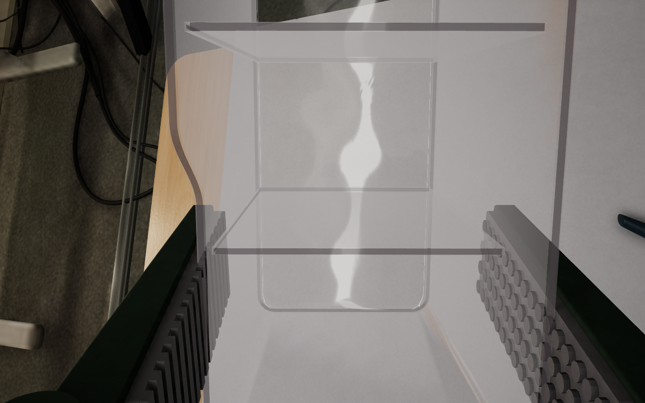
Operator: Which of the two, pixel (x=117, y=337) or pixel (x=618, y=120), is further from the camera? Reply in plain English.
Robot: Pixel (x=618, y=120) is farther.
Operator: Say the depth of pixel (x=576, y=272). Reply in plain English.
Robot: Roughly 10.8cm.
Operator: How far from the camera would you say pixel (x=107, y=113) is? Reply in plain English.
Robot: Roughly 153.7cm from the viewpoint.
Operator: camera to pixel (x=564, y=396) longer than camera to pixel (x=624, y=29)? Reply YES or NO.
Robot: NO
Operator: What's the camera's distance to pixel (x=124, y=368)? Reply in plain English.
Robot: That's 8.2cm.
